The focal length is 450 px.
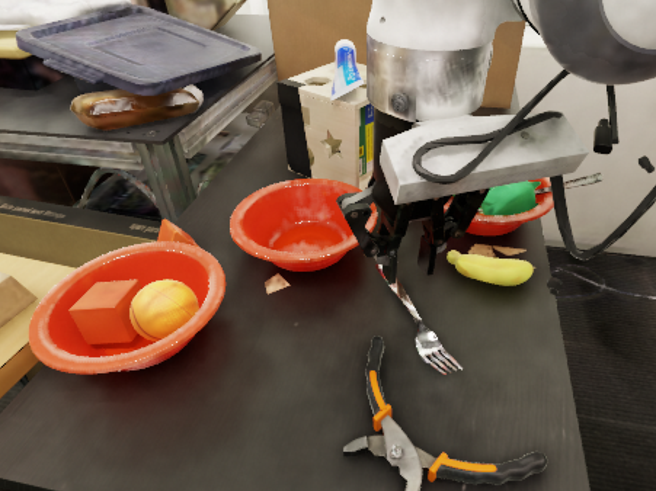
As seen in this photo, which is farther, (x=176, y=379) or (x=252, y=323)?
(x=252, y=323)

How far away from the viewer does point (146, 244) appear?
0.527m

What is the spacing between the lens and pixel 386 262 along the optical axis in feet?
1.401

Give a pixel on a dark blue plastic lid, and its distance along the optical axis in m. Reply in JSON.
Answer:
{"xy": [153, 42], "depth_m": 0.846}

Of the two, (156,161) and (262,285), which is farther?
(156,161)

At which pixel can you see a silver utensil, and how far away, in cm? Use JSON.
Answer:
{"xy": [426, 346], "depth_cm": 44.3}

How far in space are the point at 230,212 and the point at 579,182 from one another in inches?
18.40

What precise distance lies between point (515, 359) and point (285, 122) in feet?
1.544

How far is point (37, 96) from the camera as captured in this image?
85.2 centimetres

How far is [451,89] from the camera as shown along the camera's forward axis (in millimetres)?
295

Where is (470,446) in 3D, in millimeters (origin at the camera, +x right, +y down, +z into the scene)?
(117, 165, 363)

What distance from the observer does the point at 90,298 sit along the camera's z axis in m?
0.460

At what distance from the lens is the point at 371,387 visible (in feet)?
1.298

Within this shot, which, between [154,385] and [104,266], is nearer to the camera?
[154,385]

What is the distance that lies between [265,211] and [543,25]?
43.5 centimetres

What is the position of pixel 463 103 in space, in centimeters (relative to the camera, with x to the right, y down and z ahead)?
(9.3, -9.7, 30.4)

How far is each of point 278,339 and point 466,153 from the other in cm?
28.3

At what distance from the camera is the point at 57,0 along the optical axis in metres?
0.850

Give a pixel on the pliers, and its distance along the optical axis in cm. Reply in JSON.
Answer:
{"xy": [514, 471], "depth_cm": 32.8}

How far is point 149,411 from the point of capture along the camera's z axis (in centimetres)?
41.6
